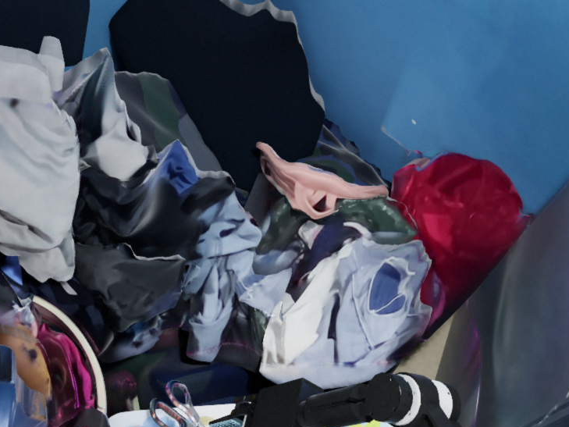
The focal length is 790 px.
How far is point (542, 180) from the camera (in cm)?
150.6
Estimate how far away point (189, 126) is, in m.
1.717
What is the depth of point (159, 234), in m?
1.448
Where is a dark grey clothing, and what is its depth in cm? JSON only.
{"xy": [161, 284], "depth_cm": 145.2}
